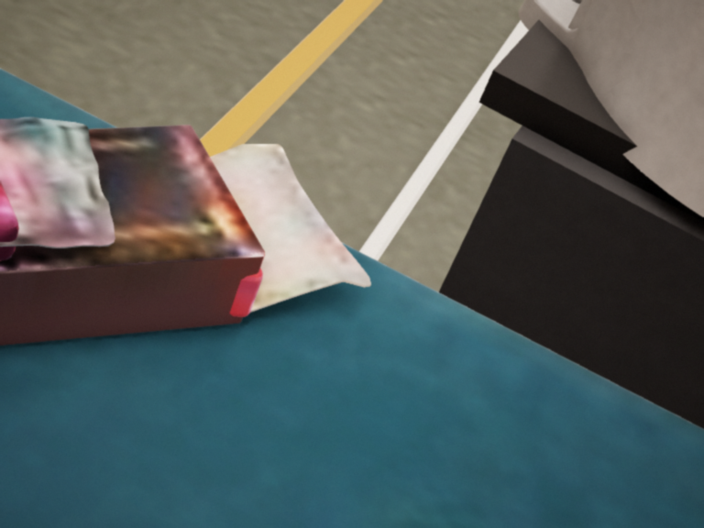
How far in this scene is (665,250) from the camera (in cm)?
37.4

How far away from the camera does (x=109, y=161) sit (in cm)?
27.1

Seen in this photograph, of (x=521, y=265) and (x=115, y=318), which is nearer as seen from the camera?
(x=115, y=318)

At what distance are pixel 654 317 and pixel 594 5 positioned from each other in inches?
3.90

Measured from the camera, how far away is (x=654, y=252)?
1.232 feet

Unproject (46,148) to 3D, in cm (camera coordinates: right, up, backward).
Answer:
(-6.3, 2.4, -26.1)

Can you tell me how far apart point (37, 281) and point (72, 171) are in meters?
0.026

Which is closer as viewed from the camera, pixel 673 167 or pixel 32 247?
pixel 32 247

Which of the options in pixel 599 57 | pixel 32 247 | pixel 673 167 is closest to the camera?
pixel 32 247

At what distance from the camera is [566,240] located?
1.268 feet

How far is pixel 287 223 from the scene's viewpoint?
0.962 feet

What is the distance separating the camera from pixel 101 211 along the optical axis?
25.1 cm

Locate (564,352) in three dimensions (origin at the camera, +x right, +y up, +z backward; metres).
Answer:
(0.068, -0.028, -0.407)

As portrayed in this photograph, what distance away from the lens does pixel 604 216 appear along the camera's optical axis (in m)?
0.377

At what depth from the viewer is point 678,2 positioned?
1.197 feet

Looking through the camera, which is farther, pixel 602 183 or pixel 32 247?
pixel 602 183

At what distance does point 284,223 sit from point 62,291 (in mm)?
63

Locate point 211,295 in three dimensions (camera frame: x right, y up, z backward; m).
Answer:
(-0.030, -0.007, -0.267)

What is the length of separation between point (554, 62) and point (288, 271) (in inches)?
5.91

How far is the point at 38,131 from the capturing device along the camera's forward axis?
0.262 metres

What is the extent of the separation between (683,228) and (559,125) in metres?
0.048

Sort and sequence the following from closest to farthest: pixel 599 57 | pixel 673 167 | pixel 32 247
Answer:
1. pixel 32 247
2. pixel 673 167
3. pixel 599 57

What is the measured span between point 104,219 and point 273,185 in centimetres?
6.1
